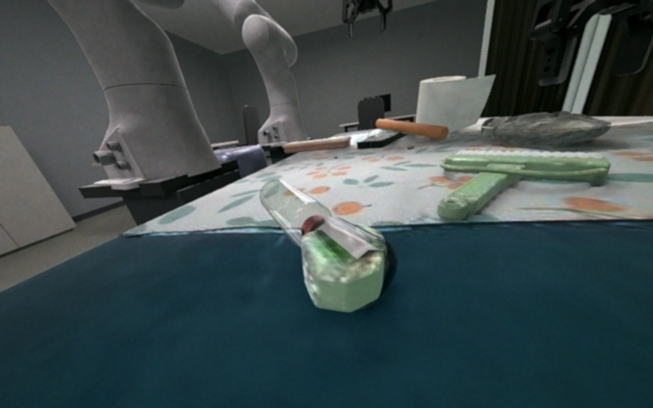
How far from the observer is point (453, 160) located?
203 millimetres

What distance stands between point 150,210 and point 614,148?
62.7 cm

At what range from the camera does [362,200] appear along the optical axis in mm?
169

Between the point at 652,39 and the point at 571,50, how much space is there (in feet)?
0.304

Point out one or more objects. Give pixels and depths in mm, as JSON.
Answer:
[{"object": "small clear bottle", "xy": [284, 208], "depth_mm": 113}, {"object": "white toilet paper roll", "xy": [461, 99], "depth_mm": 447}, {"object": "brown wooden stick", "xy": [417, 128], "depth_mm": 475}, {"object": "long rounded block", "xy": [318, 147], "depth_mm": 539}, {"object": "green brush", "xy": [483, 187], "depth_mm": 132}]

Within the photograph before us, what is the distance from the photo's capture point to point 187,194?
323 mm

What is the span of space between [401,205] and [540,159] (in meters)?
0.120

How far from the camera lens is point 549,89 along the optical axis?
106.1cm

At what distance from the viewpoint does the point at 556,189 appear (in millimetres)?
141

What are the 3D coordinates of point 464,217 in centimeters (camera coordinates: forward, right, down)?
(12.0, 8.2, 0.8)

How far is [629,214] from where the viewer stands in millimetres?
103

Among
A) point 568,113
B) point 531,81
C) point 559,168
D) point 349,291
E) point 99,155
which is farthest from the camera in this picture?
point 531,81

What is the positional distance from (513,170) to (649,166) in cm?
11.6

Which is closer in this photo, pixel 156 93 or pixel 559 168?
pixel 559 168

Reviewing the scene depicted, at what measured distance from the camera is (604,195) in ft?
0.405

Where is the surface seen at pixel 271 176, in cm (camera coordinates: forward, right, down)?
(31.0, -8.5, -4.3)

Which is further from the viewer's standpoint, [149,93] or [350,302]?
[149,93]

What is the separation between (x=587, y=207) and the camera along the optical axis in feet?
0.373
